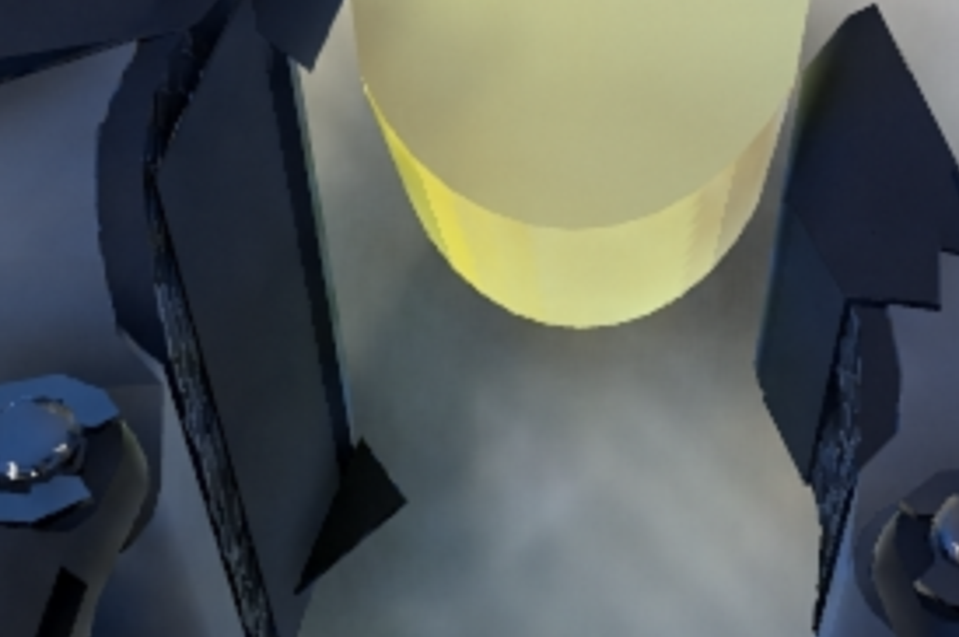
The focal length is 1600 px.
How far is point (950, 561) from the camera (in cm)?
8.2
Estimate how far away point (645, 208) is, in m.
0.11
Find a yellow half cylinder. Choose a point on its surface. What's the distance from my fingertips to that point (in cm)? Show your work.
Where the fingertips would meet: pixel (576, 88), depth ≈ 13.1 cm
Yellow half cylinder: pixel (677, 75), depth ≈ 11.4 cm
Ahead = object depth - fingertip depth = 11.4 - 13.1 = -1.7 cm
Right of the fingertips ≈ 0.7 cm
Down from the fingertips ≈ 0.1 cm
Total distance = √(ahead² + right² + down²) = √((-1.7)² + 0.7² + 0.1²) = 1.8 cm
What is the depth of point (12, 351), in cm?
8.6
